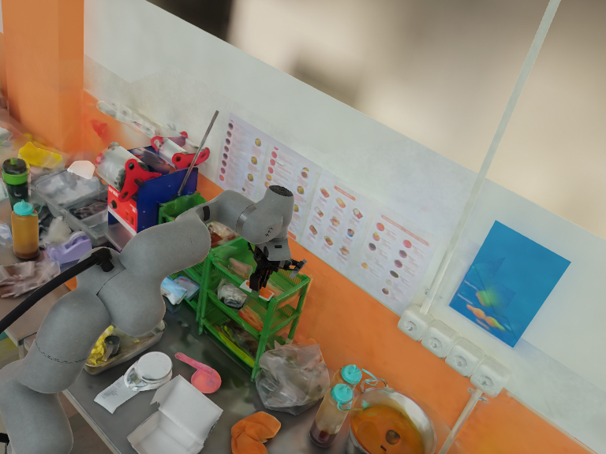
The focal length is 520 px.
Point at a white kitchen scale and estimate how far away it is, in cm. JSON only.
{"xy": [147, 370], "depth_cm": 162.9}
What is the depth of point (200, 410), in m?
1.47
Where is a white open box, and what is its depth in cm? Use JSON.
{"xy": [166, 430], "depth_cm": 150.8}
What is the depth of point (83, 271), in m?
1.01
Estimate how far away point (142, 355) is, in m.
1.72
